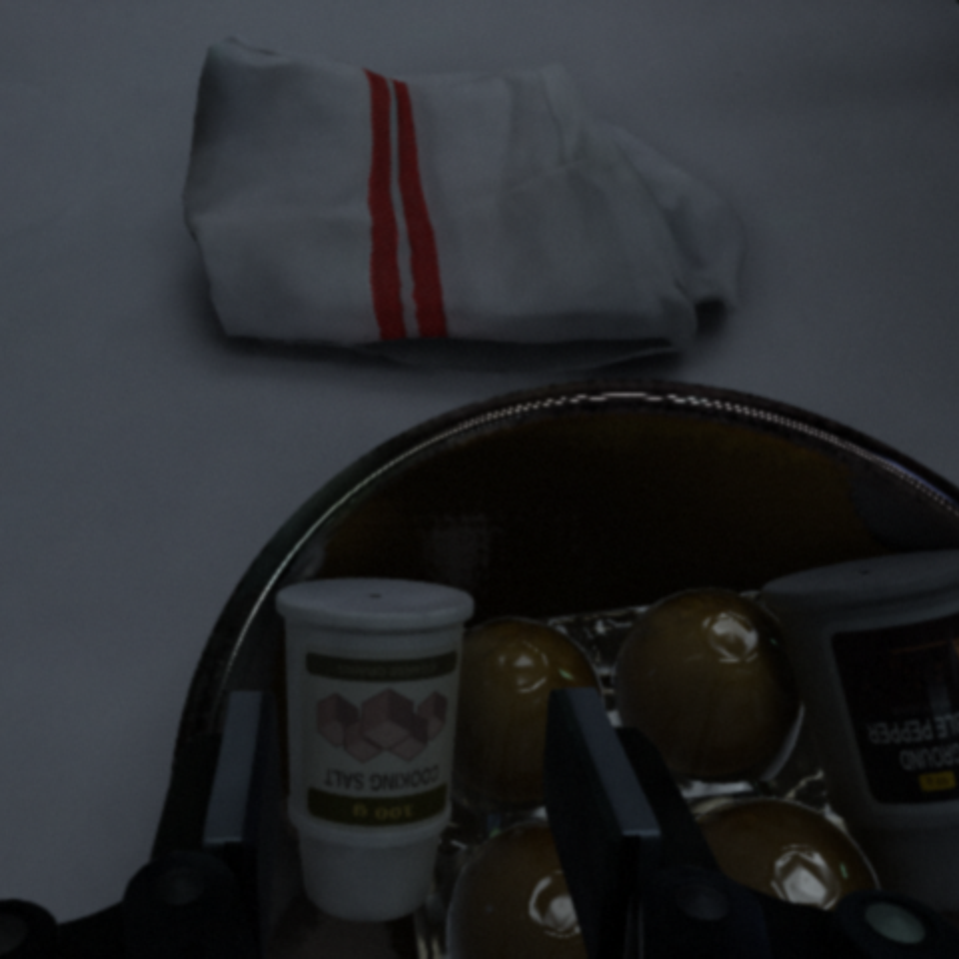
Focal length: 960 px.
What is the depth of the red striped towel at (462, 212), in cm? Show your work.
Physical size ≈ 20.6 cm
Edges: (186, 185), (746, 240)
Apparent size = √((746 − 186)² + (240 − 185)²) = 563 px
Distance = focal length × physical size / apparent size = 960 × 20.6 / 563 = 35.1 cm
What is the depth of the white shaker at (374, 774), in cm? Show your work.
Physical size ≈ 7.4 cm
Edges: (374, 579), (374, 921)
Apparent size = 921 − 579 = 342 px
Distance = focal length × physical size / apparent size = 960 × 7.4 / 342 = 20.8 cm
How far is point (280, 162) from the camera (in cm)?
35.9
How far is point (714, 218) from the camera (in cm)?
35.0
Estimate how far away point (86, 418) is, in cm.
36.1
